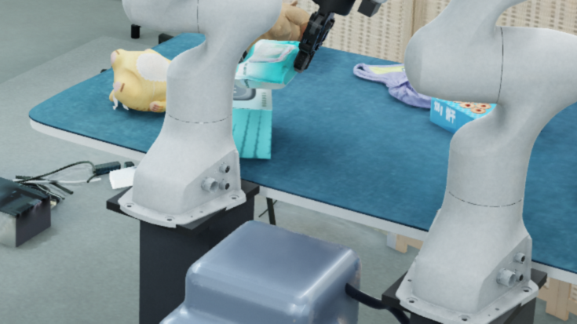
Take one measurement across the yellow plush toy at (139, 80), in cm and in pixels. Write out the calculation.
Real size: about 11.6 cm
Endpoints: (138, 110), (141, 51)
Size in pixels = sqrt((141 - 138)^2 + (110 - 51)^2) = 59 px
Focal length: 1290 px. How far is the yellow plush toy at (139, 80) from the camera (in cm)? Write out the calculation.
Distance = focal length * real size / size in pixels = 1290 * 11.6 / 59 = 253.6 cm
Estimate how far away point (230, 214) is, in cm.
215.5
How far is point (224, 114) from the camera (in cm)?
210.8
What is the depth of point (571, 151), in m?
2.37
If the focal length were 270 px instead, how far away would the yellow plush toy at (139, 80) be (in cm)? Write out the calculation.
Distance = focal length * real size / size in pixels = 270 * 11.6 / 59 = 53.1 cm
